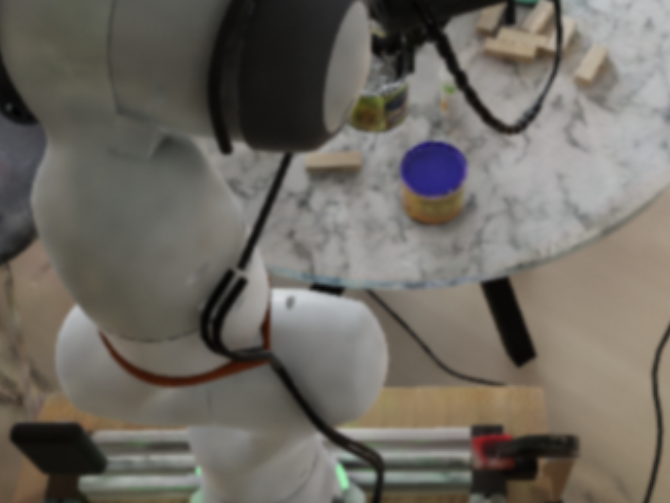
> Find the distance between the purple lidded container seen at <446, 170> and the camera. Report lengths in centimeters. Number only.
120.0
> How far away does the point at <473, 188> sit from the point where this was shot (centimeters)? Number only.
126.4
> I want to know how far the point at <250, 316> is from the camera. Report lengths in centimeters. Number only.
60.5
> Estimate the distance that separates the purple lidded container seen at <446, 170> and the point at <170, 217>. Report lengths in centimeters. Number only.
75.3
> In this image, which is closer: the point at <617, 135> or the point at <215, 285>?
point at <215, 285>
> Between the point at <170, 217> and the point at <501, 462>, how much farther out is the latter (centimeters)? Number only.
54.4
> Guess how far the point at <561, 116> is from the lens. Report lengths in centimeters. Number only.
132.2
